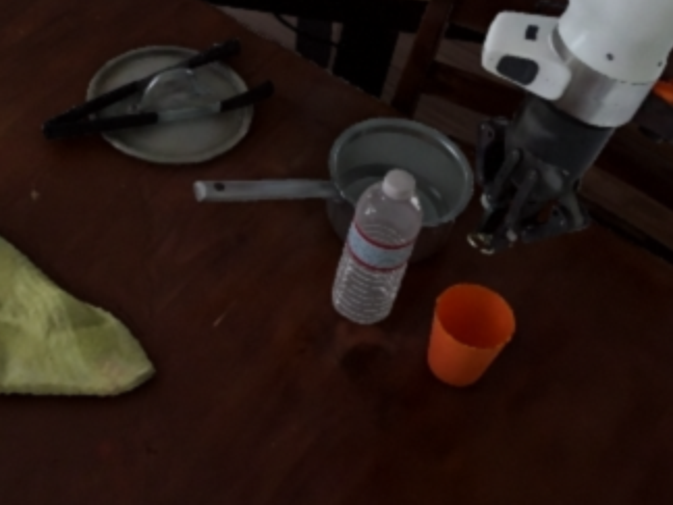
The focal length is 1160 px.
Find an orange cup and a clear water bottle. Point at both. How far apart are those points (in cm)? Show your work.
Orange cup: pixel (455, 343), depth ~ 108.6 cm
Clear water bottle: pixel (377, 285), depth ~ 112.9 cm
Gap across the image ~ 8.5 cm
Depth gap = 112.9 - 108.6 = 4.3 cm
Distance = sqrt(gap across the image**2 + depth gap**2) = sqrt(8.5**2 + 4.3**2) = 9.5 cm
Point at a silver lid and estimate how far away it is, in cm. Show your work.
Pixel: (202, 138)
Edge pixels: (124, 152), (246, 129)
Apparent span = sqrt((246 - 124)**2 + (152 - 129)**2) = 124 px
Actual span ~ 14.5 cm
Depth = focal length * actual span / apparent span = 1160 * 14.5 / 124 = 135.6 cm
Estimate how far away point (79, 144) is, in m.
1.303
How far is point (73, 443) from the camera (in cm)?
105.2
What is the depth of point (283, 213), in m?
1.274
